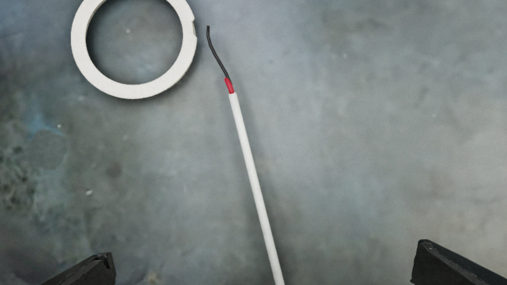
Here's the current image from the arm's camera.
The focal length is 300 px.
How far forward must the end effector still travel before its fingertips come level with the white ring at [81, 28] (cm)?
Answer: ~15.3 centimetres
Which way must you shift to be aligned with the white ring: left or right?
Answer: left
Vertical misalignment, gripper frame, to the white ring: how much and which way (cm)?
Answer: up: 5.6 centimetres
